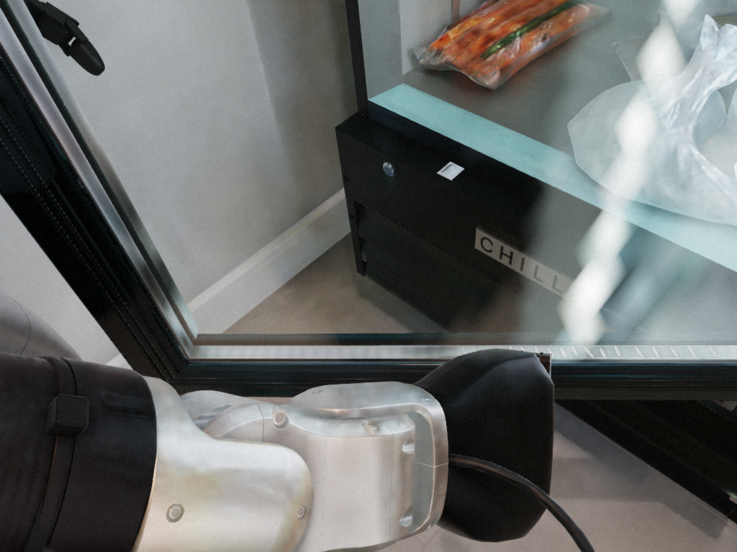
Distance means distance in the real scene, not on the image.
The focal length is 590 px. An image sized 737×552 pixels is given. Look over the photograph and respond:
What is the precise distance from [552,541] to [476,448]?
2.586 ft

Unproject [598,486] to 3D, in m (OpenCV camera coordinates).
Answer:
(0.372, 0.341, 0.962)

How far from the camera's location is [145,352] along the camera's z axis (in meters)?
0.55

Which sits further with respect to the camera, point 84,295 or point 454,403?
point 84,295

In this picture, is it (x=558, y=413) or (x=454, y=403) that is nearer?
(x=454, y=403)

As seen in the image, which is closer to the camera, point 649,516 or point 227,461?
point 227,461

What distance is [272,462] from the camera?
0.17m

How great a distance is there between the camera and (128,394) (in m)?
0.15

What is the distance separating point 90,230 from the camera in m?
0.42

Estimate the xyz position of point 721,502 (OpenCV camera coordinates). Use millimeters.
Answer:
(480, 308, 808)

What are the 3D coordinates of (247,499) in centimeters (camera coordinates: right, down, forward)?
(-3.2, 6.0, 16.0)

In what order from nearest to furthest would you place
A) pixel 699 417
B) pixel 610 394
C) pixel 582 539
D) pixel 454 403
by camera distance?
pixel 582 539
pixel 454 403
pixel 610 394
pixel 699 417

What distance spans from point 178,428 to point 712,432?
76.6 cm

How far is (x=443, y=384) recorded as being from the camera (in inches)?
10.02

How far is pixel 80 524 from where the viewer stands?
0.434 ft

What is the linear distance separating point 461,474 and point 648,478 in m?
0.87

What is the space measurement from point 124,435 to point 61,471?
1.6cm

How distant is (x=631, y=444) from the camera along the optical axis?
0.87 m

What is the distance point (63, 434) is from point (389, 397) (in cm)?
11.5

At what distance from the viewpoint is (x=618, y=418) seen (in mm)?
845

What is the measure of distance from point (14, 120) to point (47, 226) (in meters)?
0.09

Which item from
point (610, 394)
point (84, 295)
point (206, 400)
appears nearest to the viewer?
point (206, 400)

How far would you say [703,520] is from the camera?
915mm
